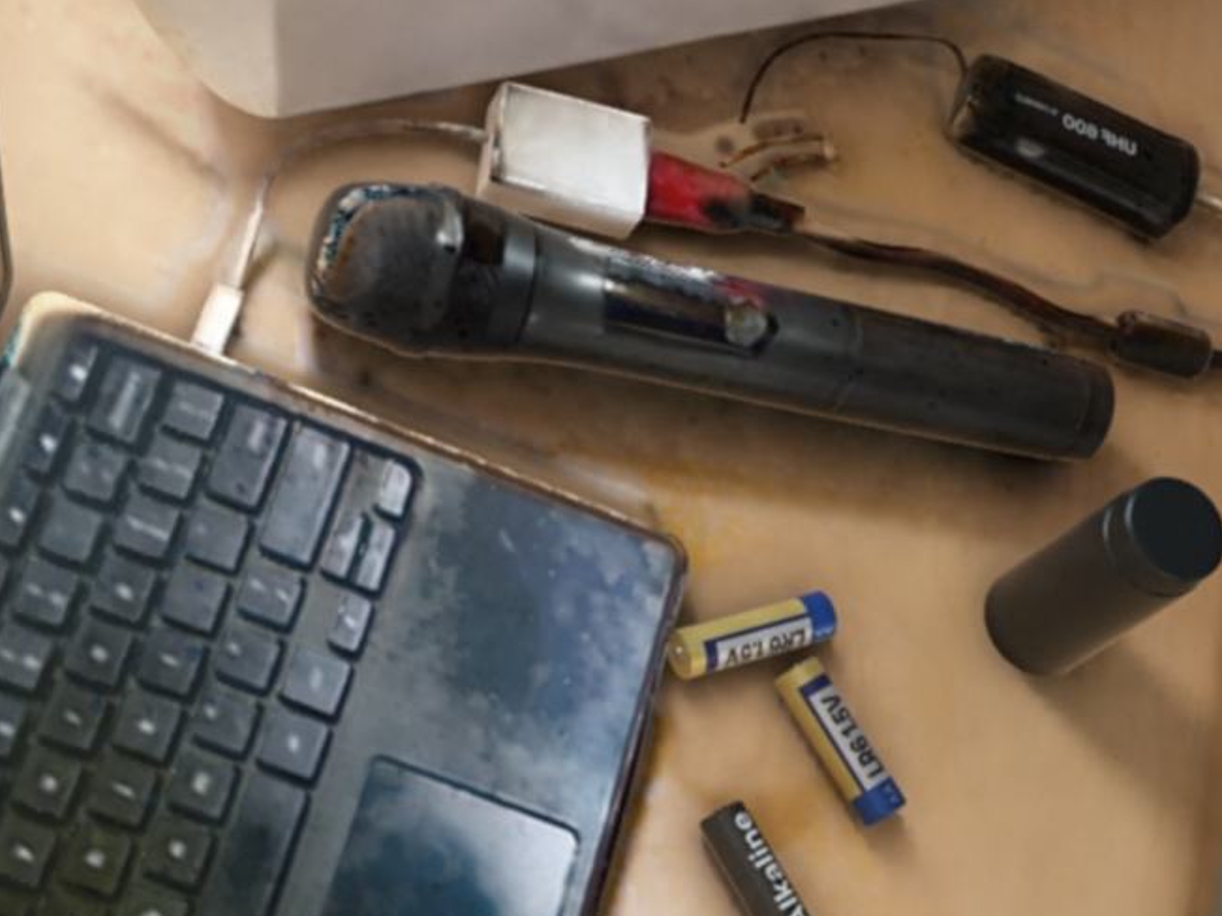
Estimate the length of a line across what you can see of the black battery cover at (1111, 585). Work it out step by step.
Actual size ≈ 3.4 cm
Opposite edges: (1072, 526), (1138, 626)
Apparent size = √((1138 − 1072)² + (626 − 526)²) = 120 px
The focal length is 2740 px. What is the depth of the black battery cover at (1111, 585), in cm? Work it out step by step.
Depth = focal length × actual size / apparent size = 2740 × 3.4 / 120 = 77.6 cm
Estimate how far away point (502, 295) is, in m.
0.779
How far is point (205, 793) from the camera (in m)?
0.731
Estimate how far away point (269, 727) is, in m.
0.743
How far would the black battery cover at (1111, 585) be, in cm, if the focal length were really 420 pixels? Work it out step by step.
Depth = focal length × actual size / apparent size = 420 × 3.4 / 120 = 11.9 cm
